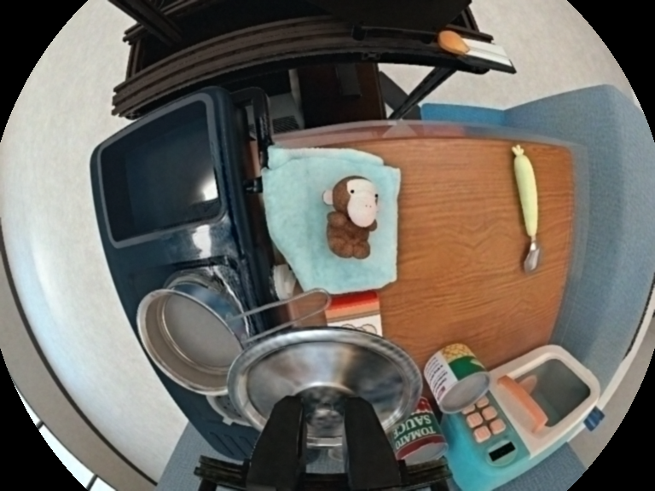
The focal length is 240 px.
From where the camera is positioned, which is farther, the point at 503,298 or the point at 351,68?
the point at 351,68

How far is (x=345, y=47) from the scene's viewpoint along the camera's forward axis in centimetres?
17.4

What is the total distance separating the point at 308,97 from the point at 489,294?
69.5cm

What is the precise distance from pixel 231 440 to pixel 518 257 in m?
0.428

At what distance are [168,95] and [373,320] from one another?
346mm

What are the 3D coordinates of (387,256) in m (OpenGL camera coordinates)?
(0.051, -0.009, -0.196)

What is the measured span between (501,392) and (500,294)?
0.140m

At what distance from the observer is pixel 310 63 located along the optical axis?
20.1 centimetres

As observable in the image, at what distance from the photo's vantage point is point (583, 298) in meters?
0.222

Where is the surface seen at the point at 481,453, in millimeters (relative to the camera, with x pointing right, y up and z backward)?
(160, -217, -139)

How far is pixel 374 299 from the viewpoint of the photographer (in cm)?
19.7

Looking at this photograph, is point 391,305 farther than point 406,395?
Yes

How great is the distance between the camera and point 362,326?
203 mm

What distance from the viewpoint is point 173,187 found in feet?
0.596

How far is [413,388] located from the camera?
97 millimetres

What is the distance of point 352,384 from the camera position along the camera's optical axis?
96 mm

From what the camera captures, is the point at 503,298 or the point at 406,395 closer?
the point at 406,395

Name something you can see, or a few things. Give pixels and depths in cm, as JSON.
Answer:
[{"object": "spoon", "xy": [528, 192], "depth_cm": 17.5}, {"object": "stove knob", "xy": [287, 285], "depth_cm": 18.0}, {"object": "silver pot", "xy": [165, 319], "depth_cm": 16.5}]
